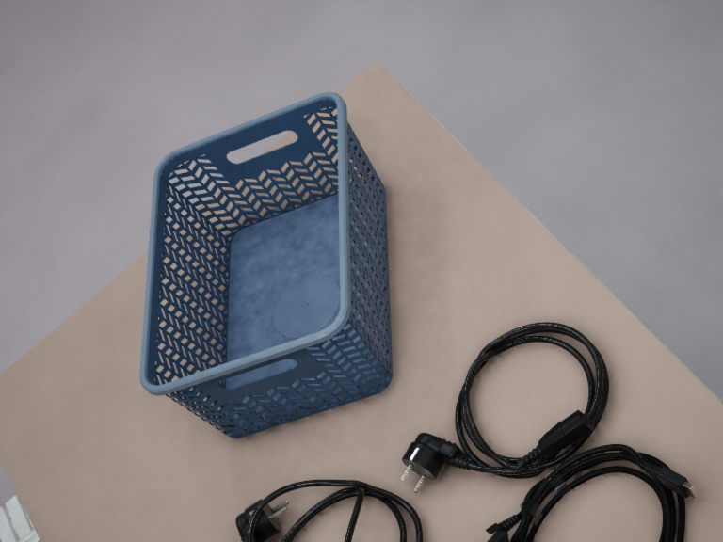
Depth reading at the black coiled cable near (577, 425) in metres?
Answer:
The camera is 1.56 m from the black coiled cable near (577, 425).
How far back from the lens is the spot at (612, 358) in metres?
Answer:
About 1.64 m.
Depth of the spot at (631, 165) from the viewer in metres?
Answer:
About 3.00 m.
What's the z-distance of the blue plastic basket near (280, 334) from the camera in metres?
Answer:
The depth is 1.85 m.
